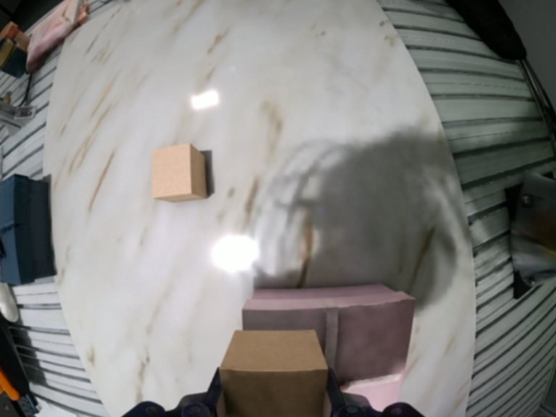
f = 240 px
Query: From this vantage point, how far off is the black jacket @ (492, 35)? A rough figure will do. Spell it out.
Result: Ten inches.
Query: How far does the tan box @ (170, 177) lie from the point of view of this shot? A rough figure will do. Spell it out.
Result: Eight inches.
Query: Who's farther from the camera here, the pink cloth @ (78, 19) or the dark blue gift box @ (39, 246)?
Result: The pink cloth.
Query: Compute the depth of pixel (252, 35) in camera coordinates. A rough figure will do. Spell it out.
Result: Eleven inches.
